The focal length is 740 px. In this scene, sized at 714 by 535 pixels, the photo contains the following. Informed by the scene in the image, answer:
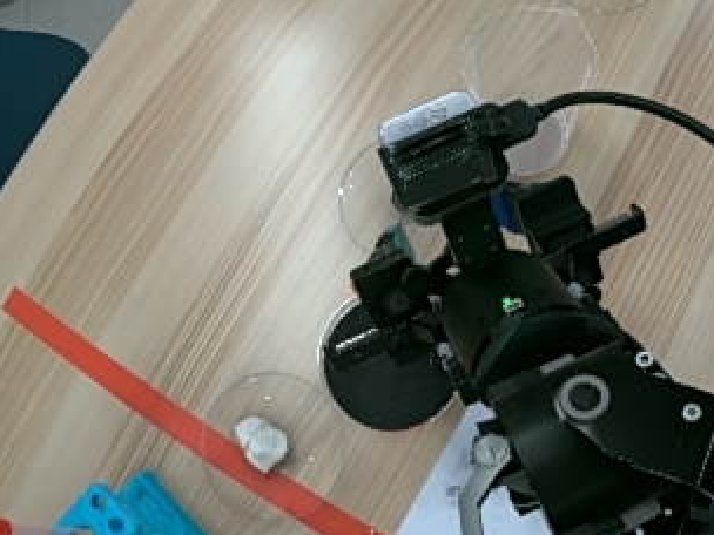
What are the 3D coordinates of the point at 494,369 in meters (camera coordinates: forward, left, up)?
(0.274, -0.052, -0.039)

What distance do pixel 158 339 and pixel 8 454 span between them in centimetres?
14.4

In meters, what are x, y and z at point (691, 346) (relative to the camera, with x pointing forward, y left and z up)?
(0.417, -0.204, -0.048)

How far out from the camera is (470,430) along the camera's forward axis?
42.6 centimetres

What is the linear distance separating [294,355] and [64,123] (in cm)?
26.8

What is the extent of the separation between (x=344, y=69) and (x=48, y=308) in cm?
27.1

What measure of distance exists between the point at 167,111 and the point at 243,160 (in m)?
0.078

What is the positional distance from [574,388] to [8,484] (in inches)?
16.45

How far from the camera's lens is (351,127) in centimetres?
49.7

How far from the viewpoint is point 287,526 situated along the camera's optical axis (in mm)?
429

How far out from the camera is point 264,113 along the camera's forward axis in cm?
51.2

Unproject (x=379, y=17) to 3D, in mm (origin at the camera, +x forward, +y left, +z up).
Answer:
(520, -14, 183)

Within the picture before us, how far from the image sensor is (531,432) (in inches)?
8.82

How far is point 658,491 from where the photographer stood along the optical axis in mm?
224

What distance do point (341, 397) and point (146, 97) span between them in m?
0.272

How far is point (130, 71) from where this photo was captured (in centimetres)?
54.5

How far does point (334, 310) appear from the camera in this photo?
46.2 centimetres

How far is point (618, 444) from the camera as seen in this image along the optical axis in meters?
0.204
